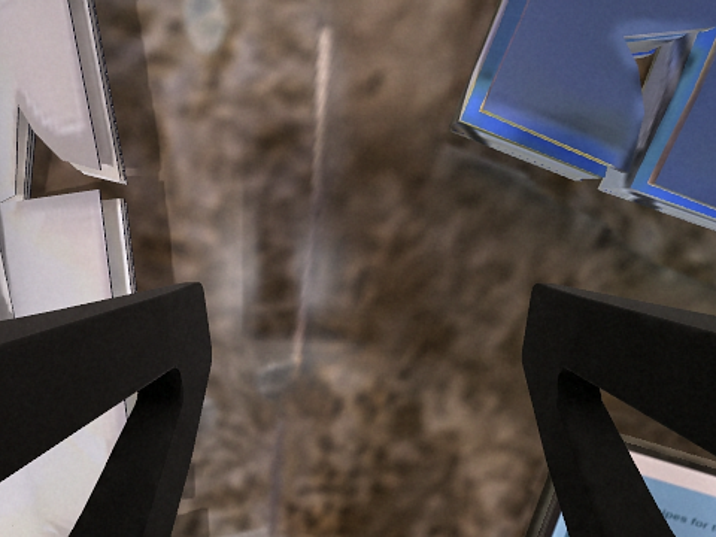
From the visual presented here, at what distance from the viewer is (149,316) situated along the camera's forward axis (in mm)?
62

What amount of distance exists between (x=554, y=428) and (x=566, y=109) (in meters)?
0.106

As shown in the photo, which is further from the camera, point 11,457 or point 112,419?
point 112,419

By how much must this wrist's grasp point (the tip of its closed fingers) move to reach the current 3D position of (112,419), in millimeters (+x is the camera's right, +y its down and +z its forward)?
(-71, 34, 67)

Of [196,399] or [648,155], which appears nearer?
[196,399]

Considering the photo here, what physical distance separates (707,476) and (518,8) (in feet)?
0.544

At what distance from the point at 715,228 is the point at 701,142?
0.137 ft

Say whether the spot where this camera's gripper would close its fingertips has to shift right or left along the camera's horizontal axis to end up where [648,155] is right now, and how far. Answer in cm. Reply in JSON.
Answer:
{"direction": "right", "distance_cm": 8.2}

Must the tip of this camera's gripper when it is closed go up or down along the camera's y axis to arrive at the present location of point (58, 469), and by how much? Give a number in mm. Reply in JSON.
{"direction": "down", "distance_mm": 55}

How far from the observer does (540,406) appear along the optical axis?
79mm

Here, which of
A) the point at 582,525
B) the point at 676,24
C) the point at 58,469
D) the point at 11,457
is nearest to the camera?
the point at 11,457

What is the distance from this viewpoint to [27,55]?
0.149 metres

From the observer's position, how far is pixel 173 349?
0.069m

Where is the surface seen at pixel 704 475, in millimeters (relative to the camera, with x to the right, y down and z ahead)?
(119, 71, 187)

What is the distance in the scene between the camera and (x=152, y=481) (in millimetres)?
65

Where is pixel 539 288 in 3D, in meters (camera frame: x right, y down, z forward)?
(0.026, 0.003, 0.080)

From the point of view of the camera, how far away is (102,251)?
145mm

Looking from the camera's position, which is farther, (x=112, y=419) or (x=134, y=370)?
(x=112, y=419)

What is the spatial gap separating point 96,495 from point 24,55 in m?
0.135

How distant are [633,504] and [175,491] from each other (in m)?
0.056

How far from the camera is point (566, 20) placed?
0.483 feet

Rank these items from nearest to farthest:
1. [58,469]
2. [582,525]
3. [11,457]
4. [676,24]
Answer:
1. [11,457]
2. [582,525]
3. [676,24]
4. [58,469]

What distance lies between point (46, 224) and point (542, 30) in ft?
0.489

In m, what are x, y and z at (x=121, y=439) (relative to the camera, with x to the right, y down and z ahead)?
(-0.030, 0.022, 0.069)

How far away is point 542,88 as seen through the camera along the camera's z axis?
0.150 meters

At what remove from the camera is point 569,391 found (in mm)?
73

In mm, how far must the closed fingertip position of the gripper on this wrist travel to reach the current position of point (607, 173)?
125
